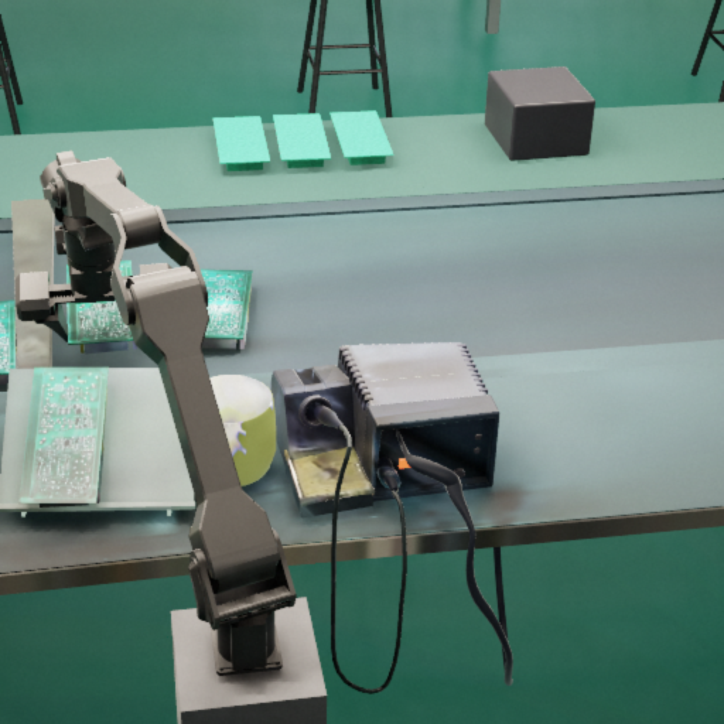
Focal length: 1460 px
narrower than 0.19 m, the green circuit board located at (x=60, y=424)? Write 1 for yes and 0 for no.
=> 1
